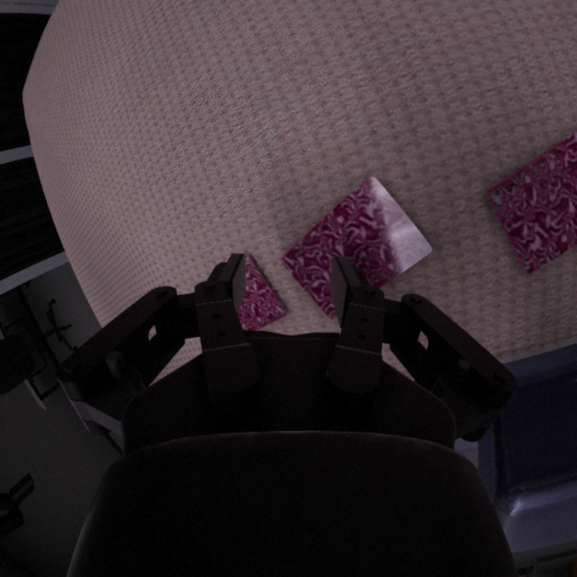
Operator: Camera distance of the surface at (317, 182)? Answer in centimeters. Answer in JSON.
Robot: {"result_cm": 17}
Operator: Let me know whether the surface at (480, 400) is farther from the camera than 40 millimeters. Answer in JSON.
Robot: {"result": true}
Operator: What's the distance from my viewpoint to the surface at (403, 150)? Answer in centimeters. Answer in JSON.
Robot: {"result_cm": 14}
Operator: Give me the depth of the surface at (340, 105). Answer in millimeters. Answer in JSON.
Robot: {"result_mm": 147}
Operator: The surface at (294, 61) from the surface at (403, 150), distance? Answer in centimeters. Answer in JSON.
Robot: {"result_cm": 9}
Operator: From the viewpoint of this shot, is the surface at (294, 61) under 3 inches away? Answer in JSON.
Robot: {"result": false}
